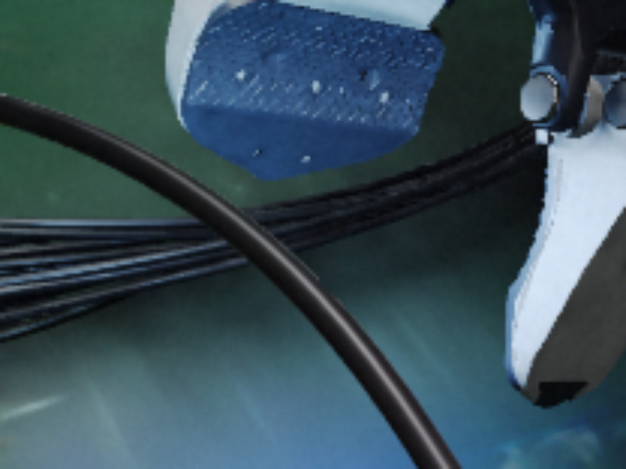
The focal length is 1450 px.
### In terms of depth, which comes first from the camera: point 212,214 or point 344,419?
Point 212,214

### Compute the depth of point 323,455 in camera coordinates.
Roughly 0.384 metres

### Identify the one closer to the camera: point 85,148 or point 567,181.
Point 85,148

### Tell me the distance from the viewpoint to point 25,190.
Roughly 0.477 metres

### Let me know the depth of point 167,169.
Roughly 0.172 metres

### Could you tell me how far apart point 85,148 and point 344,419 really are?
Roughly 0.227 metres

